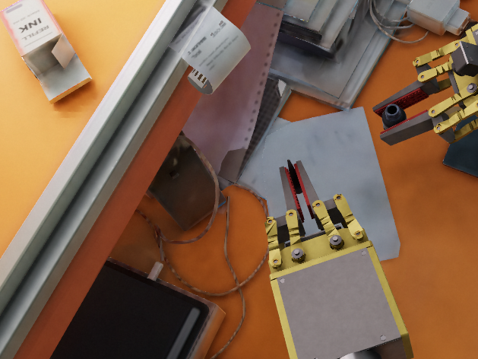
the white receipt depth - 25 inches
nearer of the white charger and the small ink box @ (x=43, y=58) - The small ink box
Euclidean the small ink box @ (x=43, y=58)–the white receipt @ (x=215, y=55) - 6 inches
